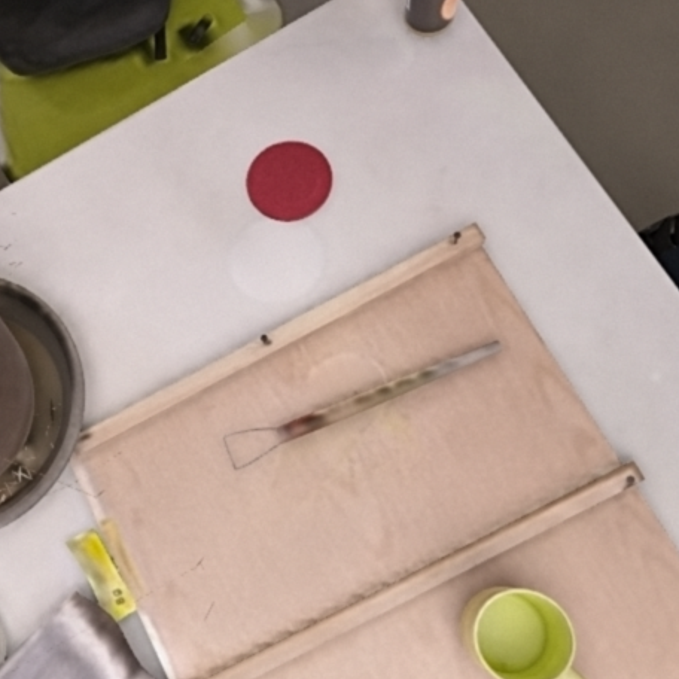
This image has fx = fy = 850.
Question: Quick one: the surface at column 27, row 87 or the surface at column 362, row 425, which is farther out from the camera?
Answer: Out of the surface at column 362, row 425 and the surface at column 27, row 87, the one further from the camera is the surface at column 27, row 87.

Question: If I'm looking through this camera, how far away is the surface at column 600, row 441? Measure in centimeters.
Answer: In camera coordinates, the surface at column 600, row 441 has a depth of 83.1 centimetres.

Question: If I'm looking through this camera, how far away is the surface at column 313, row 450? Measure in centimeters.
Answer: Measured from the camera, the surface at column 313, row 450 is 83.1 centimetres away.

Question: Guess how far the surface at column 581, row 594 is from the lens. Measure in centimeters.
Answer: From the lens, the surface at column 581, row 594 is about 79.3 centimetres away.

